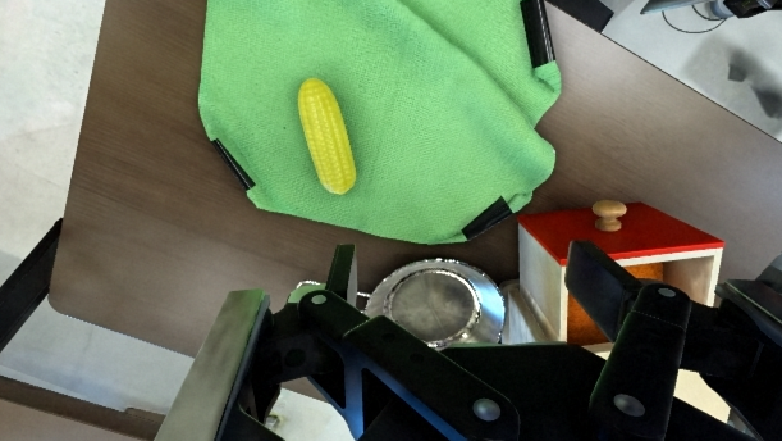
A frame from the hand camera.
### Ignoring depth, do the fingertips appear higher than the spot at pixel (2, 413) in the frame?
yes

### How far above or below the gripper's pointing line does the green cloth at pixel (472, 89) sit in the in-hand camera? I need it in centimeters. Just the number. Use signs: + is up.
6

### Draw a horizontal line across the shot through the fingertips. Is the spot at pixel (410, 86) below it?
no

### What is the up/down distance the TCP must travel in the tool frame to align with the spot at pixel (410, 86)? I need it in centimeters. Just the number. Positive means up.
6

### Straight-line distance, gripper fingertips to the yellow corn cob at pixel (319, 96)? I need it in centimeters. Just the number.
17

